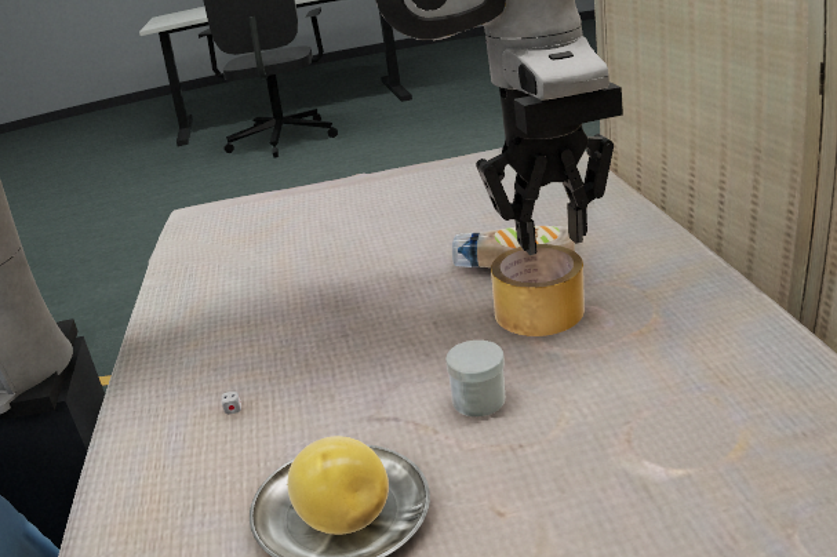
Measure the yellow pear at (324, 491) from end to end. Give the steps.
Physical size ≈ 7.0 cm
Edge pixels: (293, 507), (381, 463)
Apparent size = √((381 - 293)² + (507 - 463)²) = 98 px
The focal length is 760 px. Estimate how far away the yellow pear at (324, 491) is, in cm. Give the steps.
Distance from the camera = focal length × physical size / apparent size = 760 × 7.0 / 98 = 54.3 cm
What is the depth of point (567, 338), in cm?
72.5
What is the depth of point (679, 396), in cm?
61.1
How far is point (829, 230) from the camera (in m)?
0.76
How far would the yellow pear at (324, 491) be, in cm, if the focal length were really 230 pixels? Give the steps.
Distance from the camera = focal length × physical size / apparent size = 230 × 7.0 / 98 = 16.4 cm
